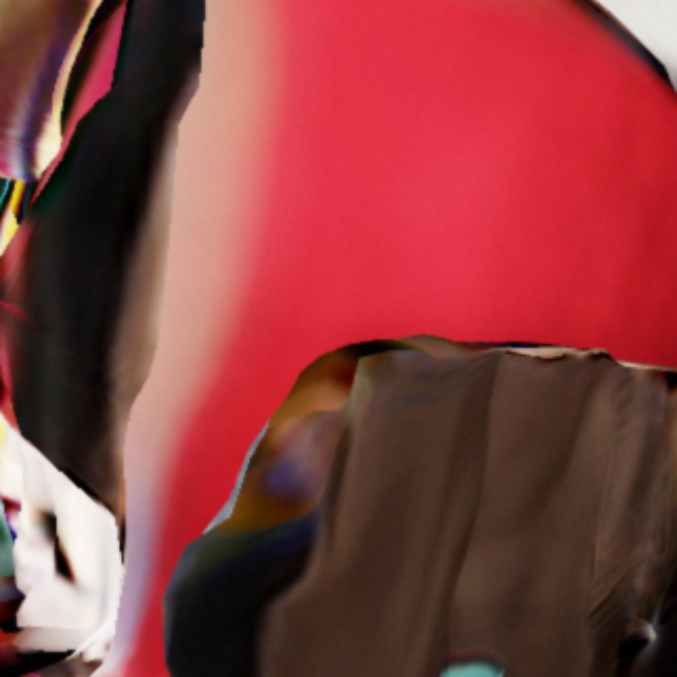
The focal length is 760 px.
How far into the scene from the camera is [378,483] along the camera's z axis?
11.2 centimetres

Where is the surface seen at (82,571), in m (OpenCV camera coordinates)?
(-0.063, 0.056, 0.172)

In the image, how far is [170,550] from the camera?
0.545ft

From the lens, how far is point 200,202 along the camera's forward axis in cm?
14.8

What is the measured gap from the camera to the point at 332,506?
0.319 feet

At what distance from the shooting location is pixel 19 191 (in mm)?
215

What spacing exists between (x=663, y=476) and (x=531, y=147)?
13.4cm

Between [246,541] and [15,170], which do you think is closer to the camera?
[246,541]

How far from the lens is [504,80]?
19.3cm

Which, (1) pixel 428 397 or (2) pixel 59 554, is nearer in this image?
(1) pixel 428 397

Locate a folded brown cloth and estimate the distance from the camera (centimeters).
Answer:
[426,487], 13.9 centimeters

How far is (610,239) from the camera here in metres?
0.24

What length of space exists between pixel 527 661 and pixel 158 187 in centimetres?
18.5

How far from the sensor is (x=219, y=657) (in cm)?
9.6

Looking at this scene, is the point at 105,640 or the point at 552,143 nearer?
the point at 105,640

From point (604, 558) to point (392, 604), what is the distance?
140 millimetres

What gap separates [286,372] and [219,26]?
78mm

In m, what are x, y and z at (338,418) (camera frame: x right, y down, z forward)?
(0.000, 0.010, 0.099)
